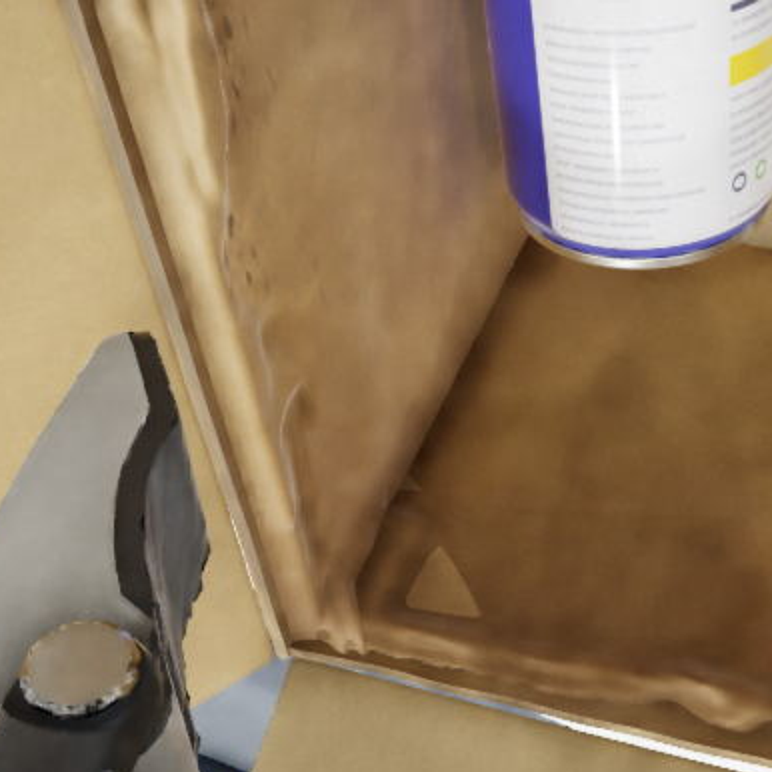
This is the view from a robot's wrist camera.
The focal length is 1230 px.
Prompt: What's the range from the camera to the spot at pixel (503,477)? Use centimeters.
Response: 27.6cm

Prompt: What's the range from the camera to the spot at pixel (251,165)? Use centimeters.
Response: 19.2cm

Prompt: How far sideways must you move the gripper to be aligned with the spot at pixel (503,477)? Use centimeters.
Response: Left 1.5cm

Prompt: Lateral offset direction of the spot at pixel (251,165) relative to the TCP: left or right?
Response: Left

